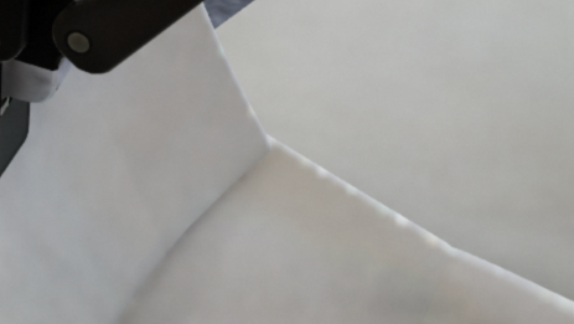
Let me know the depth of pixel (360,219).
339 mm
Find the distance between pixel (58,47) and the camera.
216 mm
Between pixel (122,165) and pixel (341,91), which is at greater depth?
pixel (341,91)
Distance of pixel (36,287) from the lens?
277 mm
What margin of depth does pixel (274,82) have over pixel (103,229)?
133 mm
